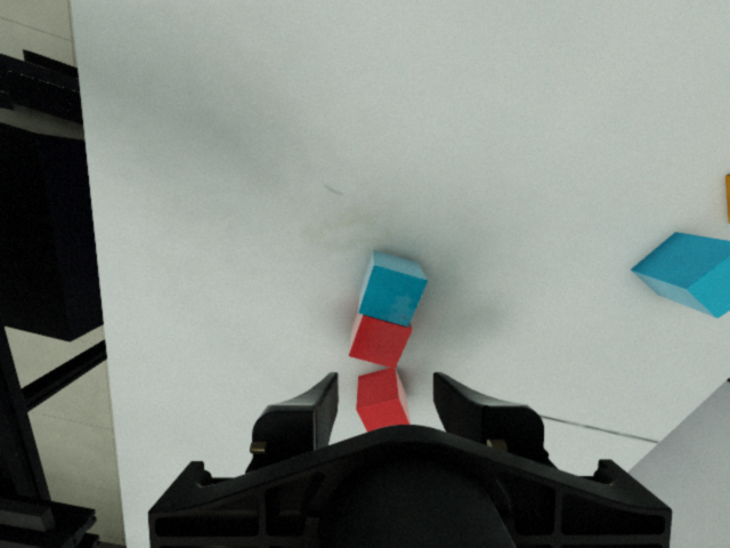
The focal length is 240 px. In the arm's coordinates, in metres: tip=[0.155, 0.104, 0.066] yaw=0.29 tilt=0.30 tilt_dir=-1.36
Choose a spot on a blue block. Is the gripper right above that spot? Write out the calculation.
Blue block: pixel (384, 285)
Where the gripper would land: (383, 361)
Error right in the picture ≈ 0.000 m
Error up in the picture ≈ 0.065 m
Picture right, in the arm's axes = (cos(yaw), sin(yaw)) = (cos(0.29), sin(0.29)) = (0.958, 0.286)
Picture up, in the arm's axes = (-sin(yaw), cos(yaw)) = (-0.286, 0.958)
Move = error right × picture right + error up × picture up = 0.000 × (0.958, 0.286) + 0.065 × (-0.286, 0.958) = (-0.019, 0.062) m
Goal = tip + move = (0.155, 0.104) + (-0.019, 0.062) = (0.136, 0.166) m
Length of the move = √((-0.019)² + 0.062²) = 0.065 m
Lined up (within 0.02 m)? 0.065 ≥ 0.02, so no
